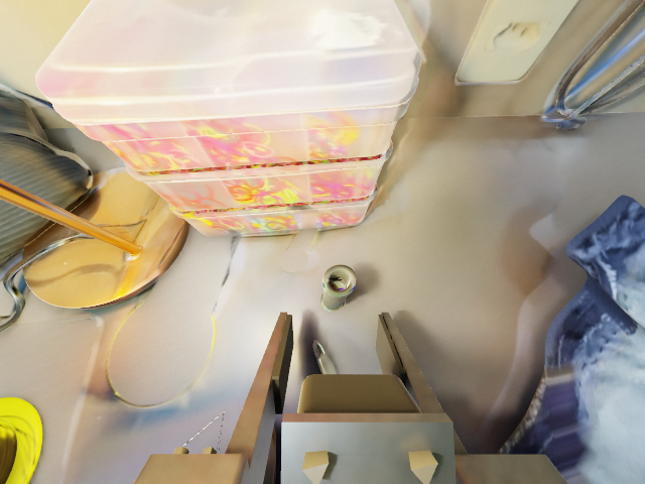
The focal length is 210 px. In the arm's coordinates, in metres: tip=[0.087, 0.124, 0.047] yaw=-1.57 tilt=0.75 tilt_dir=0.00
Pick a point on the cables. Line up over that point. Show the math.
Cables: at (611, 31)
Going straight down, the gripper lands at: (331, 330)
Offset right in the image ≈ 0.237 m
Offset up in the image ≈ 0.232 m
Image right, in the arm's axes = (cos(yaw), sin(yaw)) = (cos(-1.57), sin(-1.57)) = (0.001, -1.000)
Image up, in the arm's axes = (-sin(yaw), cos(yaw)) = (1.000, 0.001)
Move = offset right × image right + offset up × image up = 0.237 × (0.001, -1.000) + 0.232 × (1.000, 0.001) = (0.232, -0.237) m
Goal = tip + move = (0.087, 0.124) + (0.232, -0.237) = (0.319, -0.113) m
Distance to move = √(0.232² + (-0.237)²) = 0.332 m
Lined up before moving (within 0.02 m)? 0.332 ≥ 0.02, so no
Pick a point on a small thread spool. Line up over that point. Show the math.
Small thread spool: at (336, 288)
Going straight down, the gripper lands at: (331, 330)
Offset right in the image ≈ 0.002 m
Offset up in the image ≈ 0.026 m
Image right, in the arm's axes = (cos(yaw), sin(yaw)) = (cos(-1.57), sin(-1.57)) = (0.001, -1.000)
Image up, in the arm's axes = (-sin(yaw), cos(yaw)) = (1.000, 0.001)
Move = offset right × image right + offset up × image up = 0.002 × (0.001, -1.000) + 0.026 × (1.000, 0.001) = (0.026, -0.002) m
Goal = tip + move = (0.087, 0.124) + (0.026, -0.002) = (0.113, 0.122) m
Distance to move = √(0.026² + (-0.002)²) = 0.026 m
Lined up before moving (within 0.02 m)? 0.026 ≥ 0.02, so no
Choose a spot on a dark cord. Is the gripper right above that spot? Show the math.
Dark cord: at (6, 280)
Going straight down, the gripper lands at: (331, 330)
Offset right in the image ≈ -0.244 m
Offset up in the image ≈ 0.034 m
Image right, in the arm's axes = (cos(yaw), sin(yaw)) = (cos(-1.57), sin(-1.57)) = (0.001, -1.000)
Image up, in the arm's axes = (-sin(yaw), cos(yaw)) = (1.000, 0.001)
Move = offset right × image right + offset up × image up = -0.244 × (0.001, -1.000) + 0.034 × (1.000, 0.001) = (0.034, 0.244) m
Goal = tip + move = (0.087, 0.124) + (0.034, 0.244) = (0.121, 0.368) m
Distance to move = √(0.034² + 0.244²) = 0.246 m
Lined up (within 0.02 m)? 0.246 ≥ 0.02, so no
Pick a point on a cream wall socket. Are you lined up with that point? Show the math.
Cream wall socket: at (517, 38)
Going straight down, the gripper lands at: (331, 330)
Offset right in the image ≈ 0.164 m
Offset up in the image ≈ 0.236 m
Image right, in the arm's axes = (cos(yaw), sin(yaw)) = (cos(-1.57), sin(-1.57)) = (0.001, -1.000)
Image up, in the arm's axes = (-sin(yaw), cos(yaw)) = (1.000, 0.001)
Move = offset right × image right + offset up × image up = 0.164 × (0.001, -1.000) + 0.236 × (1.000, 0.001) = (0.236, -0.164) m
Goal = tip + move = (0.087, 0.124) + (0.236, -0.164) = (0.323, -0.040) m
Distance to move = √(0.236² + (-0.164)²) = 0.287 m
Lined up (within 0.02 m)? 0.287 ≥ 0.02, so no
